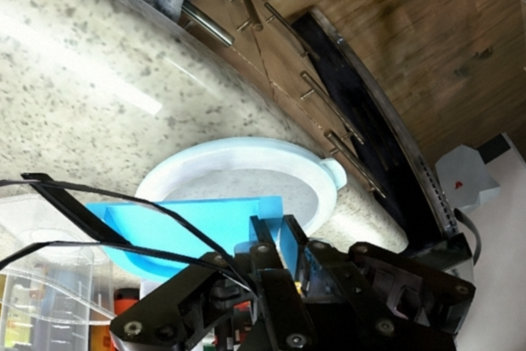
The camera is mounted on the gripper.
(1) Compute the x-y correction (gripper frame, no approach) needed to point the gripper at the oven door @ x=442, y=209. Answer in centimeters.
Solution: You'd move 35.1 centimeters right and 8.4 centimeters down.
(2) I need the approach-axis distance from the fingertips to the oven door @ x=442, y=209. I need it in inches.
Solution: About 8.6 inches, forward only.
